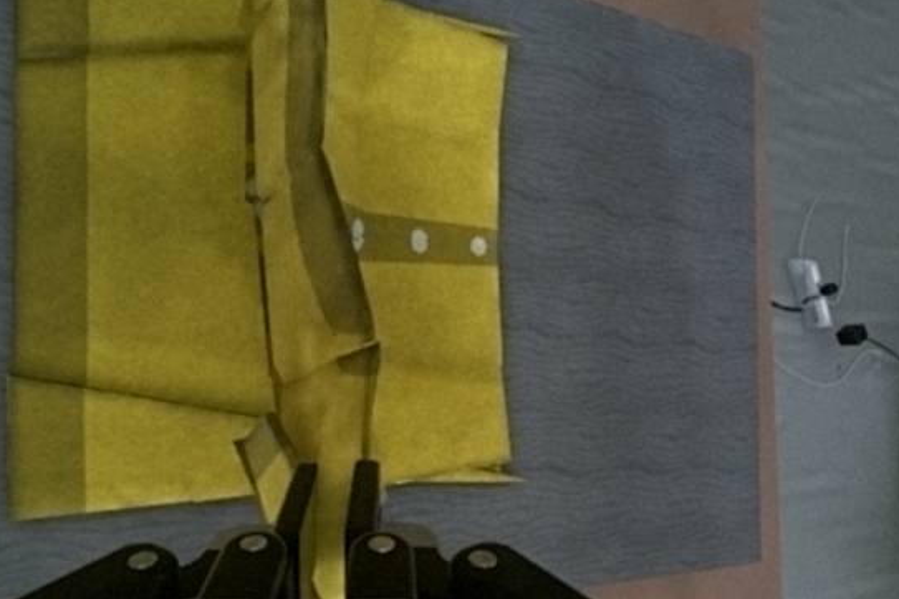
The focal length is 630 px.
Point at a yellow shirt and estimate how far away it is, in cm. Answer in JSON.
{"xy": [209, 252], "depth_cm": 29.0}
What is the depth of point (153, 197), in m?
0.281
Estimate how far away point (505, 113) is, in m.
0.366
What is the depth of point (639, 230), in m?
0.404
